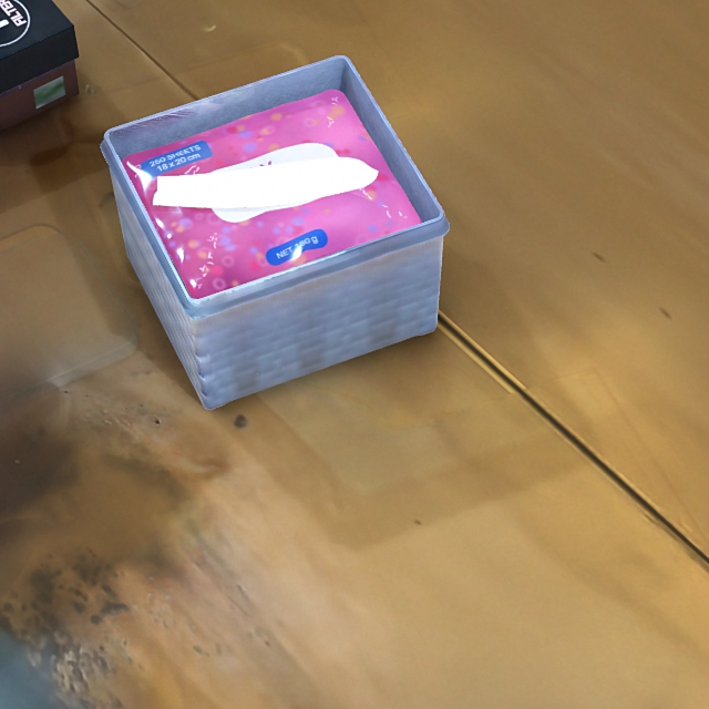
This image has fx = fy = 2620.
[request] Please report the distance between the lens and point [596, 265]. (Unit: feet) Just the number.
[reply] 4.4
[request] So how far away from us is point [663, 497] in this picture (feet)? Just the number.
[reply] 4.1
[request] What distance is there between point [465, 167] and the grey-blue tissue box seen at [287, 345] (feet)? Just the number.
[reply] 0.6
